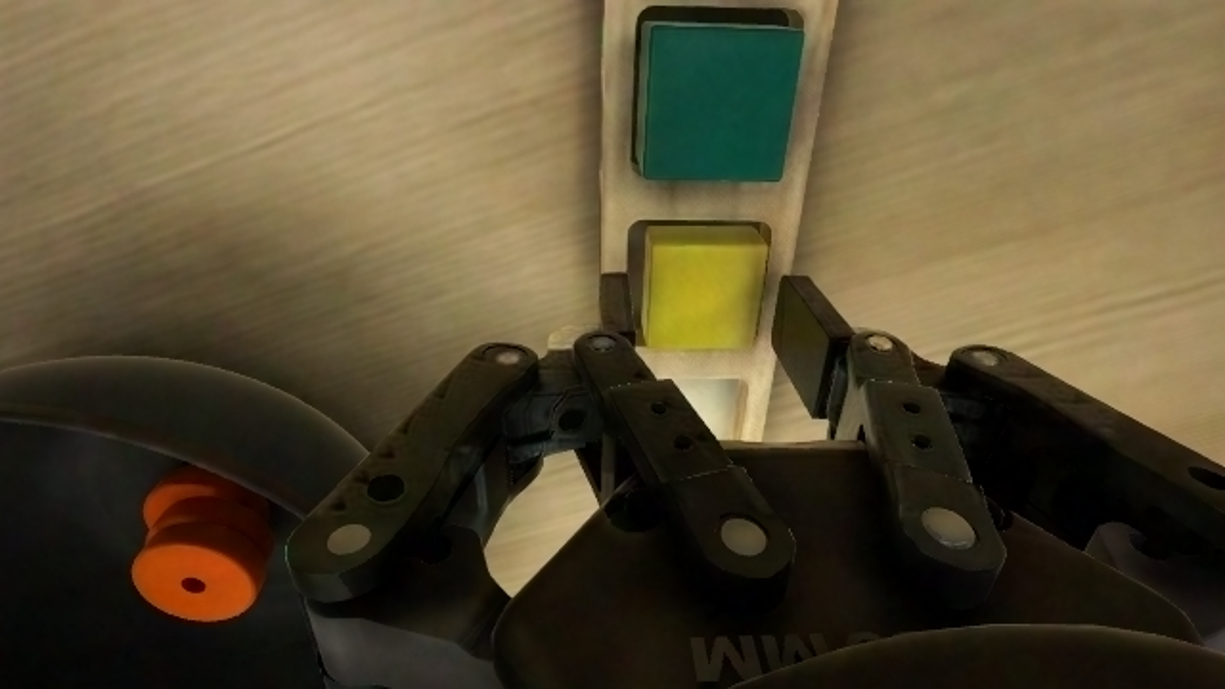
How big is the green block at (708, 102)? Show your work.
True span ≈ 3.7 cm
Edges: (637, 99), (794, 106)
Apparent span = √((794 − 637)² + (106 − 99)²) = 157 px
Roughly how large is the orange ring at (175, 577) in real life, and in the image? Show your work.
True span ≈ 3.7 cm
Edges: (145, 544), (255, 599)
Apparent span = √((255 − 145)² + (599 − 544)²) = 123 px
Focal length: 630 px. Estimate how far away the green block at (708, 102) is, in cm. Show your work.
Distance from the camera = focal length × true span ÷ apparent span = 630 × 3.7 ÷ 157 = 14.8 cm
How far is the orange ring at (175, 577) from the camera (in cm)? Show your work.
Distance from the camera = focal length × true span ÷ apparent span = 630 × 3.7 ÷ 123 = 19.0 cm
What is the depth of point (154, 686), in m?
0.233
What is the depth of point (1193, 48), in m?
0.166
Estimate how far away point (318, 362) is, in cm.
20.2
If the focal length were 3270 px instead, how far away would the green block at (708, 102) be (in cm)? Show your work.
Distance from the camera = focal length × true span ÷ apparent span = 3270 × 3.7 ÷ 157 = 77.1 cm
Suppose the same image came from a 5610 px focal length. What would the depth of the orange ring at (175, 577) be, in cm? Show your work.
Distance from the camera = focal length × true span ÷ apparent span = 5610 × 3.7 ÷ 123 = 168.8 cm
